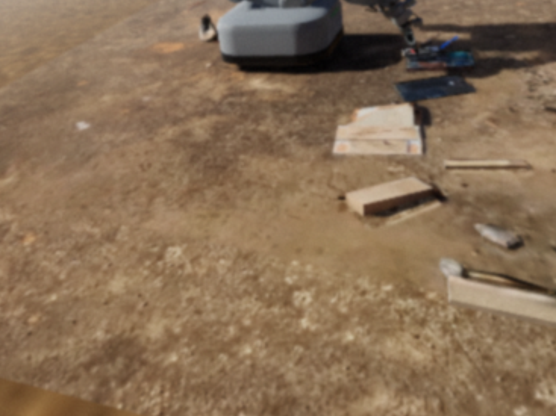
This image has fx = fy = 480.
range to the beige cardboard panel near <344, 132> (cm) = 190
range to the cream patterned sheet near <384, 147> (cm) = 177
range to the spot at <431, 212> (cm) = 144
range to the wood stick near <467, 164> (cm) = 160
